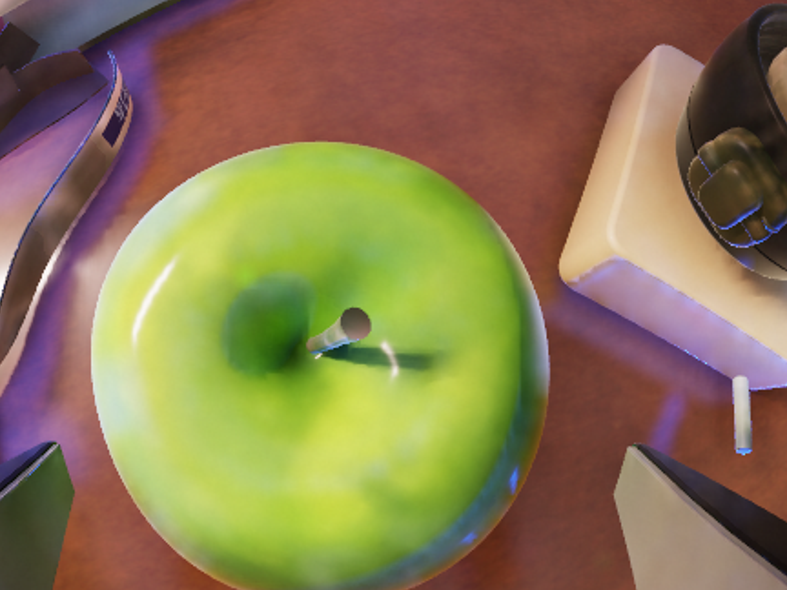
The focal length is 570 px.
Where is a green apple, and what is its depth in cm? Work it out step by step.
Pixel: (317, 421)
Edges: (102, 428), (542, 318)
Size in pixels = √((542 - 102)² + (428 - 318)²) = 454 px
Actual size ≈ 6.6 cm
Distance from the camera = focal length · actual size / size in pixels = 570 · 6.6 / 454 = 8.3 cm
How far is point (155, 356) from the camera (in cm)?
7.4
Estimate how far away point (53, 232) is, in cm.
14.2
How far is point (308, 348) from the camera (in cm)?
8.3
